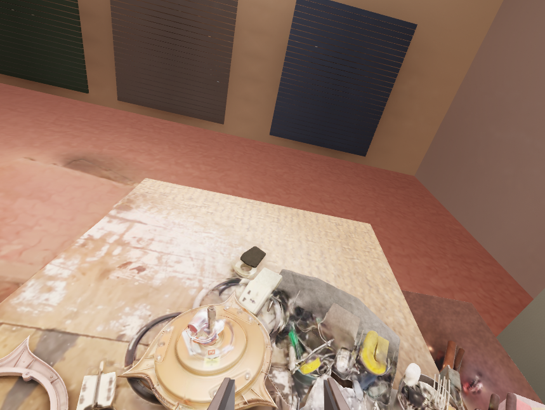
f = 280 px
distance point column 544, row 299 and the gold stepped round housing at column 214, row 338 184.9 centimeters
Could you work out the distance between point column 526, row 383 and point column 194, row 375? 128.8 centimeters
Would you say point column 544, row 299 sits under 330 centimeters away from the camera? yes
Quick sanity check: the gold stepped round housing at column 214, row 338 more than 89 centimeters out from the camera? no
